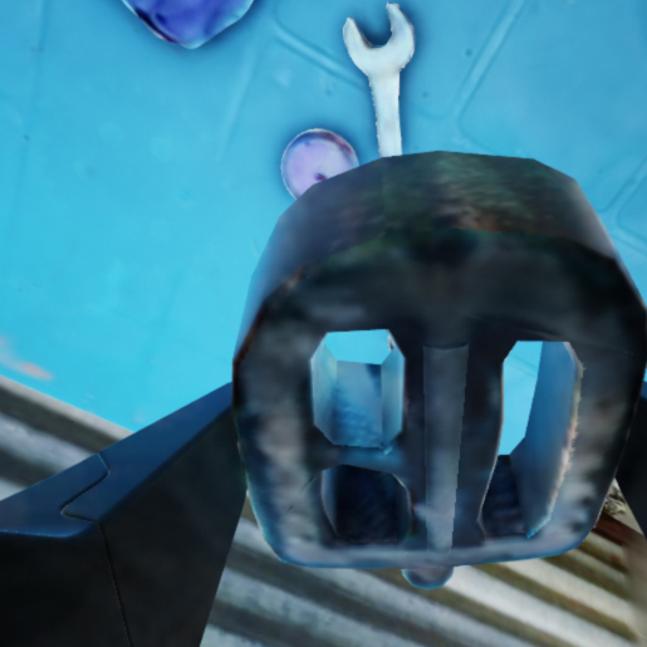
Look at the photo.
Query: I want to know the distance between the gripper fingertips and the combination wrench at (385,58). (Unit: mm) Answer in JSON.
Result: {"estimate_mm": 206}
